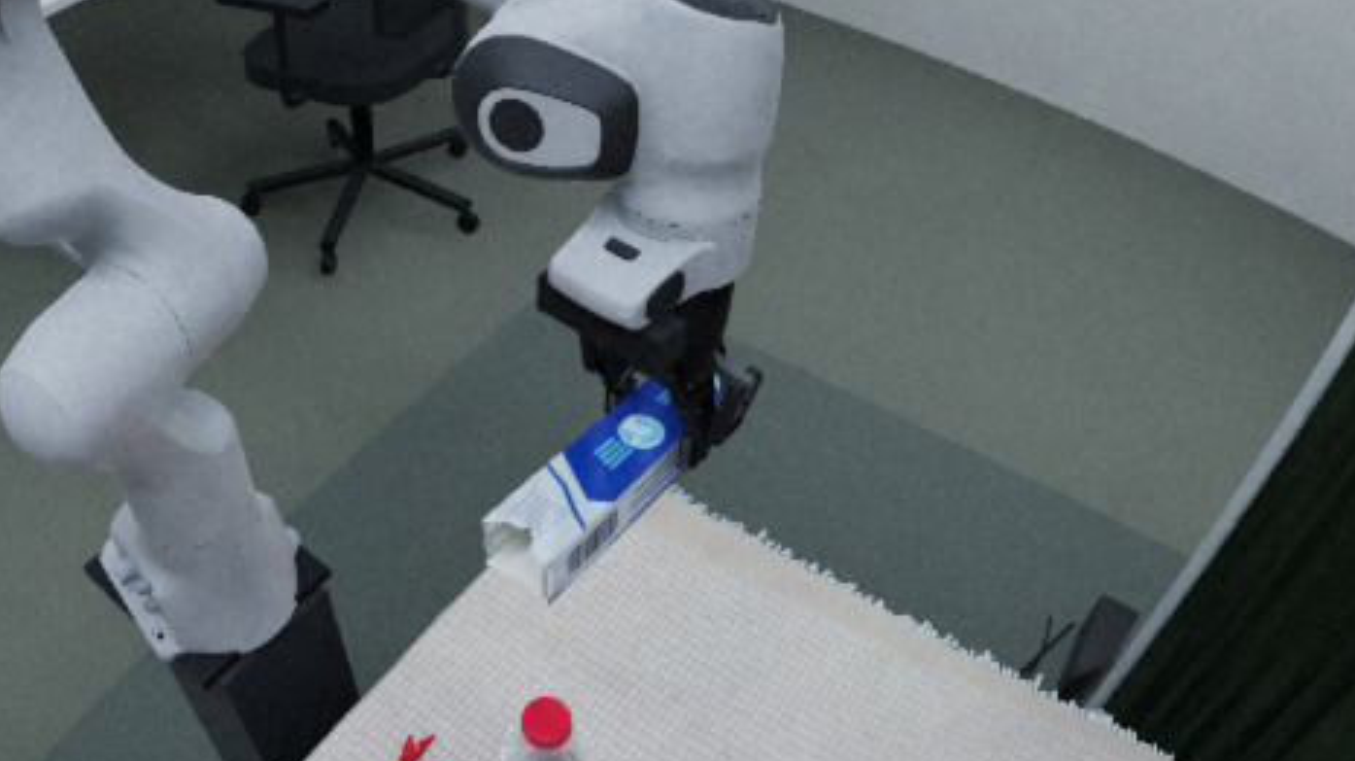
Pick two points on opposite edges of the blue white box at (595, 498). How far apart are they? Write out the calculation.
Physical size: about 6.7 cm
Endpoints: (558, 455), (623, 530)
Size in pixels = sqrt((623 - 558)^2 + (530 - 455)^2) = 99 px
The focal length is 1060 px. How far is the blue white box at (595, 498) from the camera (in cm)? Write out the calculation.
Depth = focal length * physical size / size in pixels = 1060 * 6.7 / 99 = 71.7 cm
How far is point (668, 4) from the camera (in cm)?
49.3
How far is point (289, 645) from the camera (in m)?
0.925
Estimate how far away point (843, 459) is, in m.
2.189
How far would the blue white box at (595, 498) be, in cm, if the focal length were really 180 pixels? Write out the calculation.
Depth = focal length * physical size / size in pixels = 180 * 6.7 / 99 = 12.2 cm
